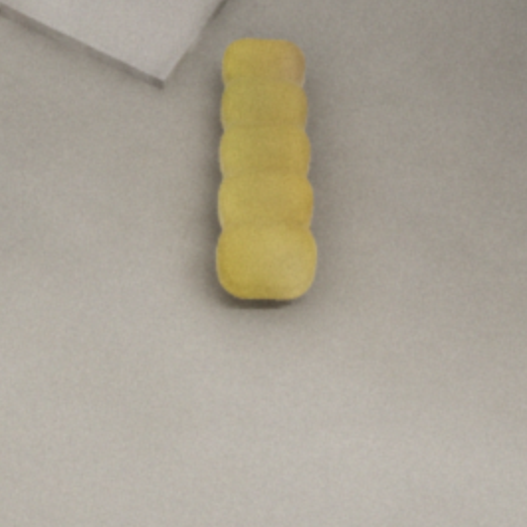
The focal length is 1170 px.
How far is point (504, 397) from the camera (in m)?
0.146
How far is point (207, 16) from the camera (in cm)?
19.9
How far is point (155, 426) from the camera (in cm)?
13.8
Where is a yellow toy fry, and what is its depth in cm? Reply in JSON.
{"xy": [270, 102], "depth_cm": 17.3}
